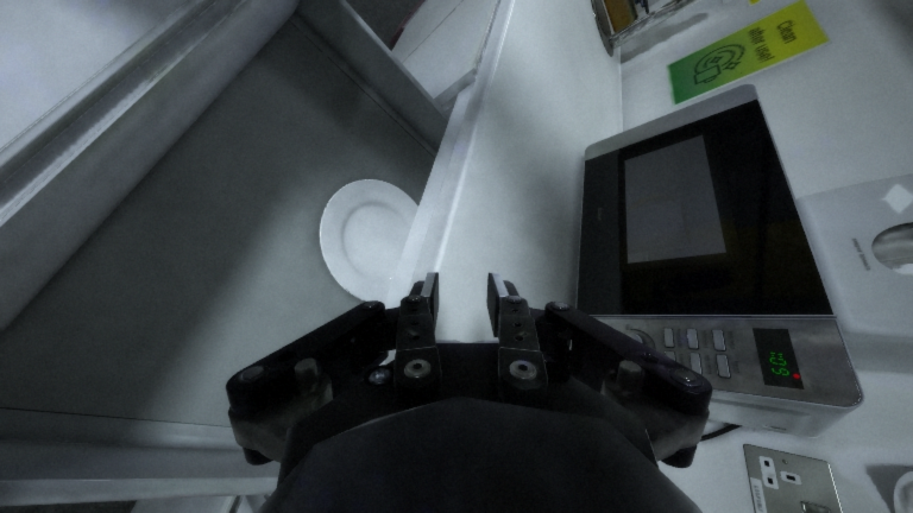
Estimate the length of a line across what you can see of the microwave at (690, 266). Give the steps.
Real size ≈ 47.8 cm
Endpoints: (639, 124), (747, 426)
Apparent size = √((747 - 639)² + (426 - 124)²) = 321 px
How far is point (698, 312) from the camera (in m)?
0.328
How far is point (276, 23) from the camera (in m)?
0.352
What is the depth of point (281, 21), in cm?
36.9
